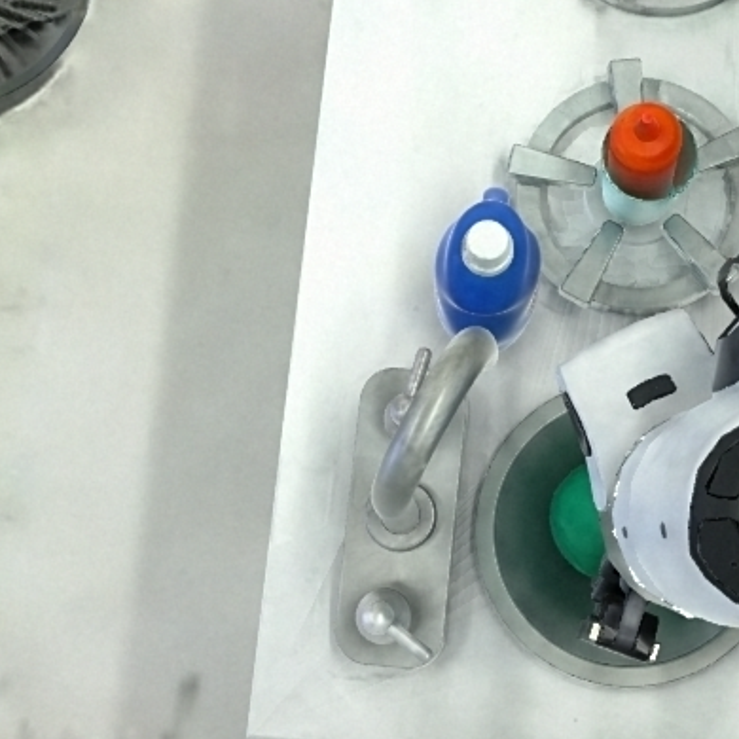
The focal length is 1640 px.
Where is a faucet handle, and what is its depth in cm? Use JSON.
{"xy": [393, 618], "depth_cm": 80.5}
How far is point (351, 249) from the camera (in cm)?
89.3
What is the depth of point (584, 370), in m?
0.701
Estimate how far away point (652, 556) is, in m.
0.598
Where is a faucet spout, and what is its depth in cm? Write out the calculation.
Position in the image: (396, 468)
Edge pixels: (382, 524), (480, 326)
Size in pixels = √((480 − 382)² + (524 − 326)²) = 221 px
True size ≈ 10.4 cm
Depth = focal length × true size / size in pixels = 1640 × 10.4 / 221 = 77.2 cm
